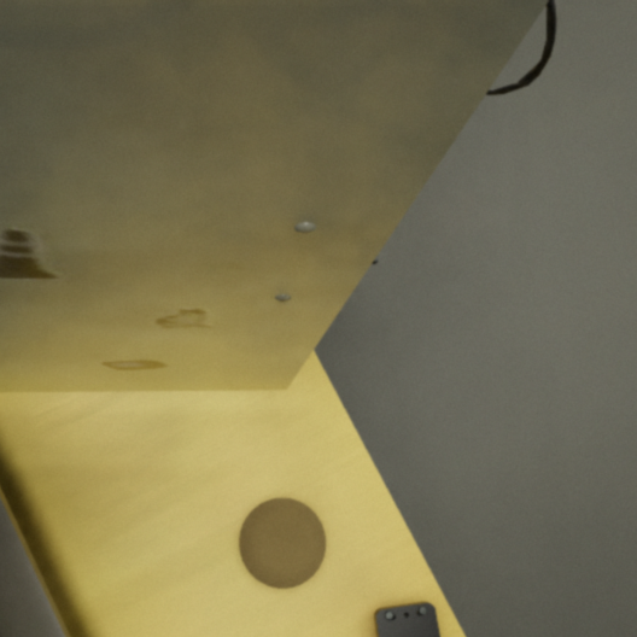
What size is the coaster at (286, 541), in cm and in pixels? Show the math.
Actual size ≈ 10.2 cm
Edge pixels: (251, 511), (313, 574)
Size in pixels = sqrt((313 - 251)^2 + (574 - 511)^2) = 88 px
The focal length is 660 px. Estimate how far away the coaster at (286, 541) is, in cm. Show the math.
Depth = focal length * actual size / size in pixels = 660 * 10.2 / 88 = 76.5 cm
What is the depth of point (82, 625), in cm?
74.3
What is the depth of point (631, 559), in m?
1.530
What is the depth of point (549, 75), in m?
1.794
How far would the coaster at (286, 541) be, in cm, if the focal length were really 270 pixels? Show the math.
Depth = focal length * actual size / size in pixels = 270 * 10.2 / 88 = 31.3 cm
